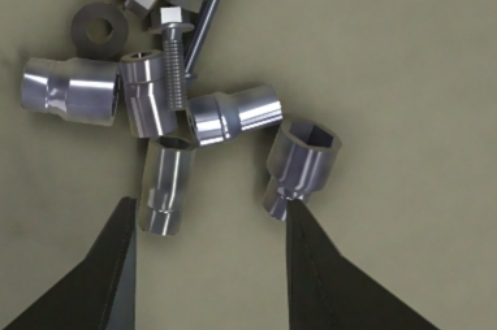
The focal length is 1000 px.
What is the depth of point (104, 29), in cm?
26.8
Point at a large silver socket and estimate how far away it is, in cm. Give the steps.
Position in the image: (294, 146)
Edge pixels: (277, 219), (316, 122)
Apparent size = sqrt((316 - 277)^2 + (219 - 122)^2) = 105 px
Actual size ≈ 2.8 cm
Depth = focal length * actual size / apparent size = 1000 * 2.8 / 105 = 26.7 cm
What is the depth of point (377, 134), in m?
0.280
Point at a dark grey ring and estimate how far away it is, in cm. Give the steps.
Position in the image: (86, 47)
Edge pixels: (70, 29), (128, 29)
Apparent size = 128 - 70 = 58 px
Actual size ≈ 1.5 cm
Depth = focal length * actual size / apparent size = 1000 * 1.5 / 58 = 25.9 cm
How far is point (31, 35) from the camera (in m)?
0.267
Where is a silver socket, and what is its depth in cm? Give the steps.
Position in the image: (174, 185)
Edge pixels: (157, 235), (174, 135)
Apparent size = sqrt((174 - 157)^2 + (235 - 135)^2) = 101 px
Actual size ≈ 2.7 cm
Depth = focal length * actual size / apparent size = 1000 * 2.7 / 101 = 26.7 cm
